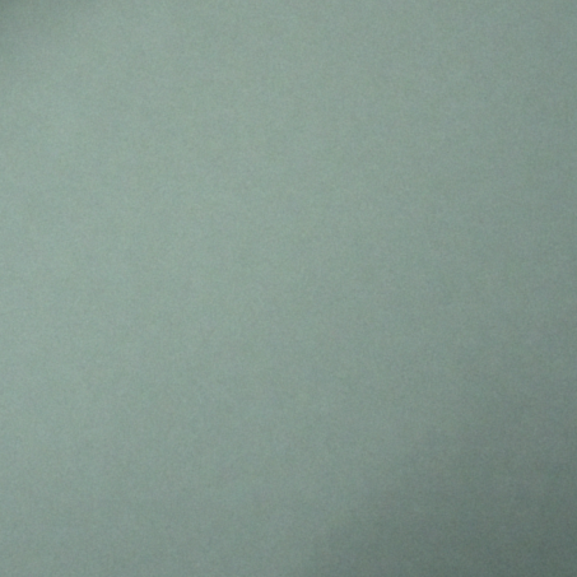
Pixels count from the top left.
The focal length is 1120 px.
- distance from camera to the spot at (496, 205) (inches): 6
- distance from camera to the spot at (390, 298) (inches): 6
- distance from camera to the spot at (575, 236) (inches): 6
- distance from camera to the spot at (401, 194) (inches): 6
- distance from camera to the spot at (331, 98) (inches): 6
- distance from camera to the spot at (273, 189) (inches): 6
